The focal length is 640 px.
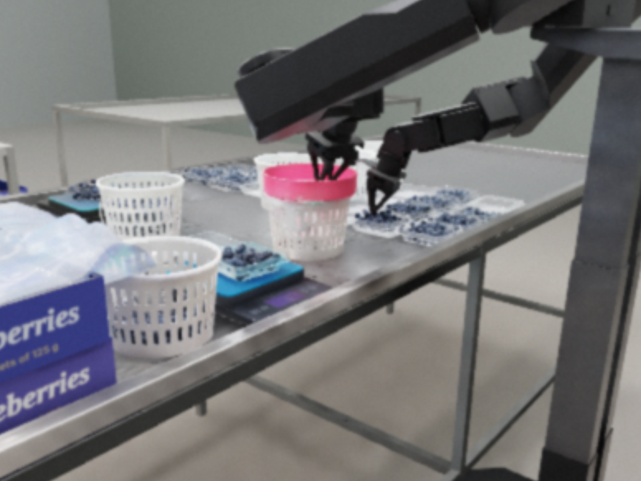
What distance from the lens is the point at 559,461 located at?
1070 millimetres

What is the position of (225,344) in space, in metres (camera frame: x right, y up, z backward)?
(-0.125, -0.138, -0.844)

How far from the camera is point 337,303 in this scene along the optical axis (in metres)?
1.011

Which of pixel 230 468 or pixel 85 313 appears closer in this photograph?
pixel 85 313

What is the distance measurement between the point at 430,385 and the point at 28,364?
199.1 centimetres

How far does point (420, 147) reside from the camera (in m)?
1.351

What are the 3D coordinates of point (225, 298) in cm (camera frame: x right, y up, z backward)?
(-14.4, -8.9, -98.0)

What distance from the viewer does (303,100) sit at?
0.866m

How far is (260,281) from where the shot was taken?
1034mm

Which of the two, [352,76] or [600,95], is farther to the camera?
[600,95]

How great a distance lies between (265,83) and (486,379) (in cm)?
196.0

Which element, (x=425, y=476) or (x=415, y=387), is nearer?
(x=425, y=476)

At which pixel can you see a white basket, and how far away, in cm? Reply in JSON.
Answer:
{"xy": [288, 214], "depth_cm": 123.2}

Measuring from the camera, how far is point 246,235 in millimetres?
1426

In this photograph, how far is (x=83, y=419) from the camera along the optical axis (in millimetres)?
688

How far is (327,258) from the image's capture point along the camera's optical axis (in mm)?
1273

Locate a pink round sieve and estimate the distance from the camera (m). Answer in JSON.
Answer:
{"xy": [309, 189], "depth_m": 1.197}

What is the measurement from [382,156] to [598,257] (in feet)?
1.861

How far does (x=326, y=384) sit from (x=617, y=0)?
1.836 m
